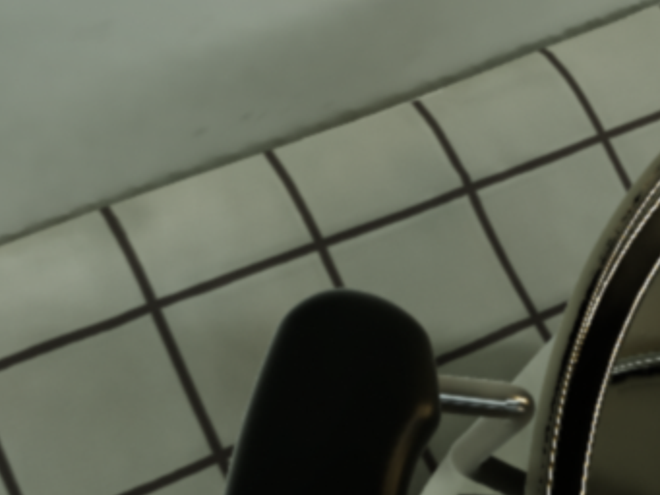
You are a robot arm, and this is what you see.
The image puts the spot at pixel x=339, y=443 at a depth of 12.3 cm.
From the viewpoint of this photo, the spot at pixel x=180, y=192 is 30.2 cm away.
In this photo, of the spot at pixel x=70, y=287 and the spot at pixel x=544, y=167, the more distant one is the spot at pixel x=544, y=167.
